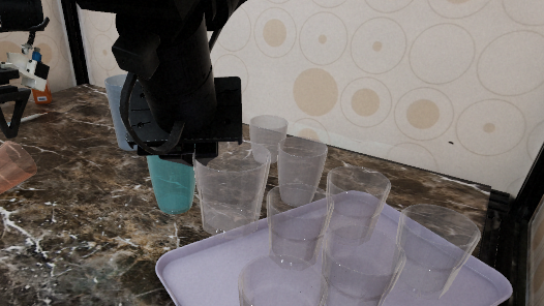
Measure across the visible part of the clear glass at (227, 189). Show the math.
Physical size ≈ 7.1 cm
Edges: (198, 192), (265, 187)
Apparent size = √((265 - 198)² + (192 - 187)²) = 67 px
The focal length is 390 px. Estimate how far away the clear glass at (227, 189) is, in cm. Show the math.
Distance from the camera = focal length · physical size / apparent size = 390 · 7.1 / 67 = 41.3 cm
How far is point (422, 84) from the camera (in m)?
0.742
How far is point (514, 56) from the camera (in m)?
0.644
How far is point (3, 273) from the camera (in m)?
0.514
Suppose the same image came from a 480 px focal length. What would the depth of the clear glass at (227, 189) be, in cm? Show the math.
Distance from the camera = focal length · physical size / apparent size = 480 · 7.1 / 67 = 50.9 cm
